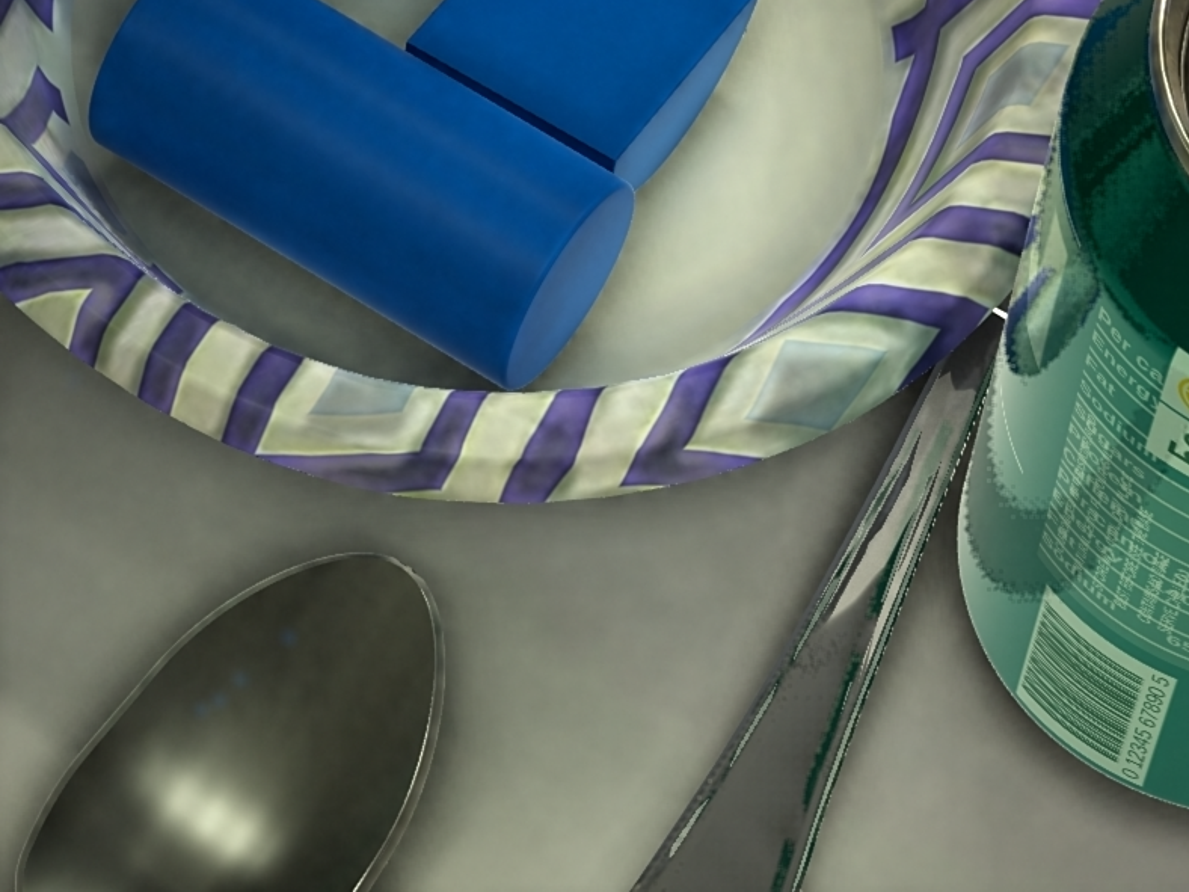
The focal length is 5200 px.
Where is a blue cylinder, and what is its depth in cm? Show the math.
Position in the image: (326, 168)
Edge pixels: (123, 20), (594, 302)
Size in pixels = √((594 - 123)² + (302 - 20)²) = 549 px
Physical size ≈ 6.4 cm
Distance = focal length · physical size / size in pixels = 5200 · 6.4 / 549 = 60.6 cm
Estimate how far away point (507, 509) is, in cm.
61.7
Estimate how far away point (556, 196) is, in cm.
59.9
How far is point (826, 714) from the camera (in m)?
0.60
